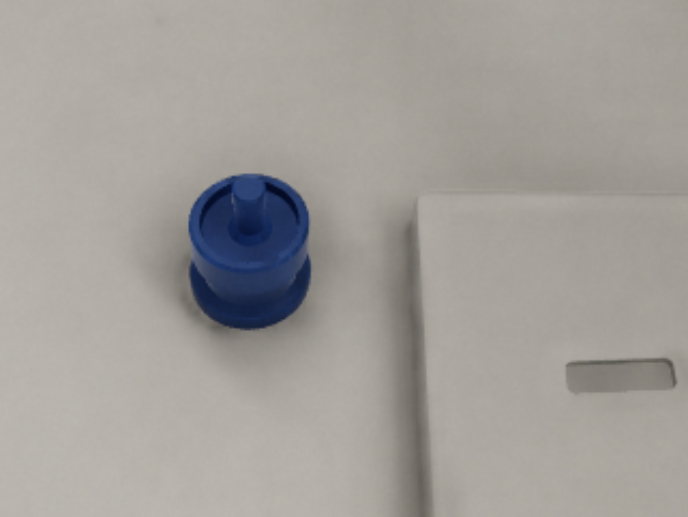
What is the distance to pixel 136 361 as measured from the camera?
14.3 centimetres

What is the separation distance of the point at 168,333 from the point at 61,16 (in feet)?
0.171

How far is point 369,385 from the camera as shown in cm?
14.2

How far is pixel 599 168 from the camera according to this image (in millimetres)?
159

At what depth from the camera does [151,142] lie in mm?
157

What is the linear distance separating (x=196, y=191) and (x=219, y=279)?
0.022 m

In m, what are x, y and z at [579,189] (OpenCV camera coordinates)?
(0.034, -0.010, 0.157)

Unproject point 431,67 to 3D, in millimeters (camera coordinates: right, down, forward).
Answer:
(13, -29, 166)

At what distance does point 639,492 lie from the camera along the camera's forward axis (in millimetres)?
127

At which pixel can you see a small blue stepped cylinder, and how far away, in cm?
[234, 215], 13.7 cm

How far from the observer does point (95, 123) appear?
15.8cm

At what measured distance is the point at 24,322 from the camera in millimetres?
145

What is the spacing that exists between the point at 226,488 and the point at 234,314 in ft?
0.067

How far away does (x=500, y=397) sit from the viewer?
0.132 metres
